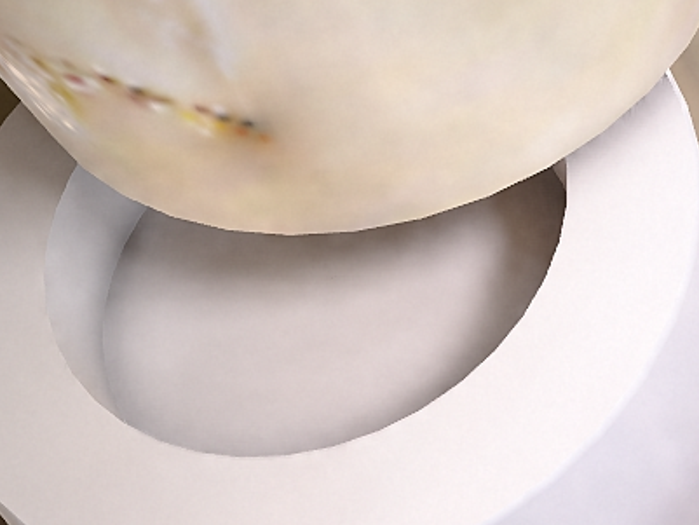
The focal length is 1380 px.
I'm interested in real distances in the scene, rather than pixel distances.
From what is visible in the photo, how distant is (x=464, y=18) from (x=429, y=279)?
0.066 m

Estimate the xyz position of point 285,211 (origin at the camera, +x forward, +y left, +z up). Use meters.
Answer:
(0.205, 0.009, 0.007)

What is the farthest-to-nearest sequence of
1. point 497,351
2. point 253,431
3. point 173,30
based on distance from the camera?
point 253,431
point 497,351
point 173,30

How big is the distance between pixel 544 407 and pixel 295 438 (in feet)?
0.158

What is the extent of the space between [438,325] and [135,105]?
0.065 metres

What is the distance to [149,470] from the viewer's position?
19.9cm

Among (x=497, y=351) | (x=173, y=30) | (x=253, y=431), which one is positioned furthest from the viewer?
(x=253, y=431)

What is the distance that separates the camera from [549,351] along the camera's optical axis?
19.2cm

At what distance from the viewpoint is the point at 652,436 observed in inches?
7.68

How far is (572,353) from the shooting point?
7.50 inches

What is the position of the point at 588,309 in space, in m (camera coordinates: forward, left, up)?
(0.194, -0.034, -0.007)

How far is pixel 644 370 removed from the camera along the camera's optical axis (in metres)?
0.187

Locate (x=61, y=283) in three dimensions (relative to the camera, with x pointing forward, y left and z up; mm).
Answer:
(229, 46, -3)

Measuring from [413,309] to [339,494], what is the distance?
4.6 centimetres

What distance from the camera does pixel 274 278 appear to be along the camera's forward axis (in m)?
0.238

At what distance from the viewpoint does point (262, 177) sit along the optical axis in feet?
0.644

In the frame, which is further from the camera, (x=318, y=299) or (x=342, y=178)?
(x=318, y=299)

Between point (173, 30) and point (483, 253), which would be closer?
point (173, 30)

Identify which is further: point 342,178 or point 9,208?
point 9,208

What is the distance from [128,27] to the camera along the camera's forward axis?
0.170 metres

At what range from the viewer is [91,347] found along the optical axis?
0.234 meters
